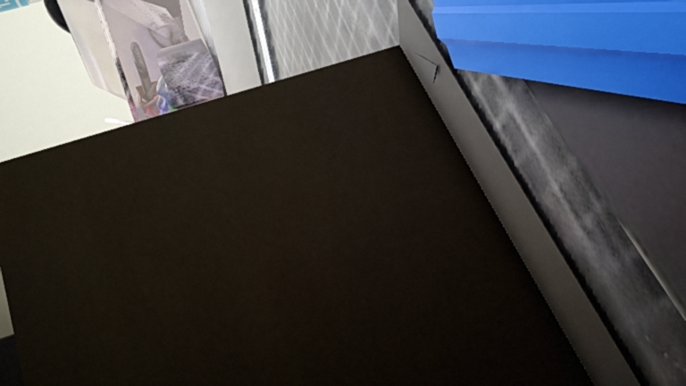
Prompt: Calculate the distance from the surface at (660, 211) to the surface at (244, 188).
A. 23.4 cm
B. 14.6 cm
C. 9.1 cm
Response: C

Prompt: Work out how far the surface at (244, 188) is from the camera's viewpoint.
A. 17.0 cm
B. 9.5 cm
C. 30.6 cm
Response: A

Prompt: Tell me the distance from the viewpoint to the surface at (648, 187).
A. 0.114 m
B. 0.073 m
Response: A

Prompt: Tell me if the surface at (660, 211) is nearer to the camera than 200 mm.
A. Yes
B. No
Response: A

